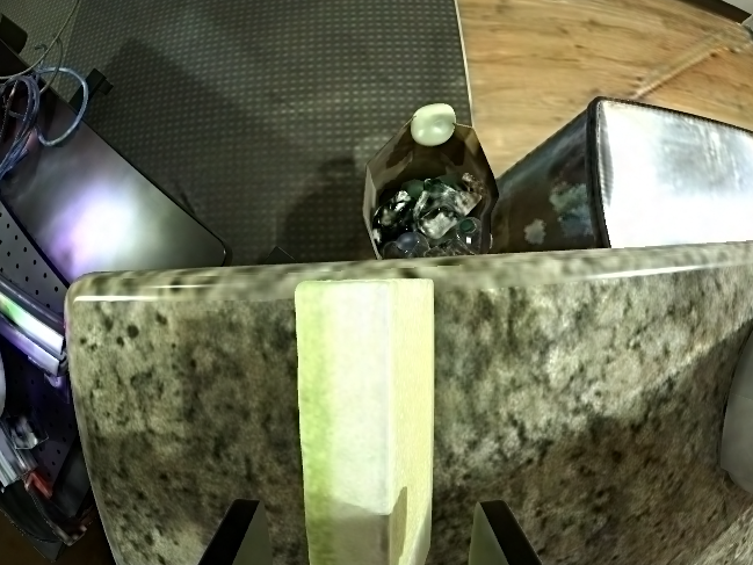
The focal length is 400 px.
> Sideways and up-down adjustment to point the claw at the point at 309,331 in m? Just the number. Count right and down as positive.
[-0.013, -0.048]
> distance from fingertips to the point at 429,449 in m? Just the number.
0.060
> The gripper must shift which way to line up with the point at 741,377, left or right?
right
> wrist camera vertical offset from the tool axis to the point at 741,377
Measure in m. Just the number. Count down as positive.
-0.003
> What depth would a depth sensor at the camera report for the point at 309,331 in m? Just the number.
0.086
